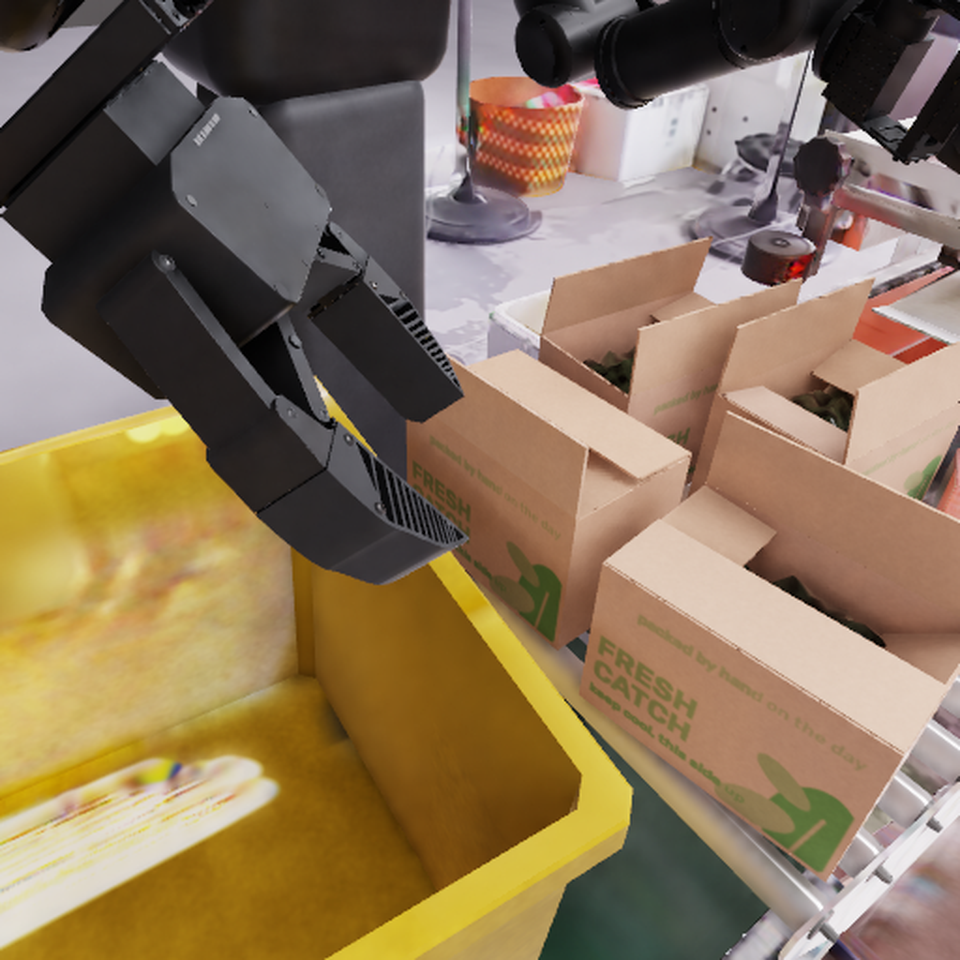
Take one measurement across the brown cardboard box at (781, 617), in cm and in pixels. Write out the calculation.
Physical size ≈ 20.5 cm
Endpoints: (682, 772), (871, 480)
Size in pixels = sqrt((871 - 682)^2 + (772 - 480)^2) = 348 px
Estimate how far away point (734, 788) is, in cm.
48.1
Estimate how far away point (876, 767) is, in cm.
39.9
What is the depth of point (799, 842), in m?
0.46
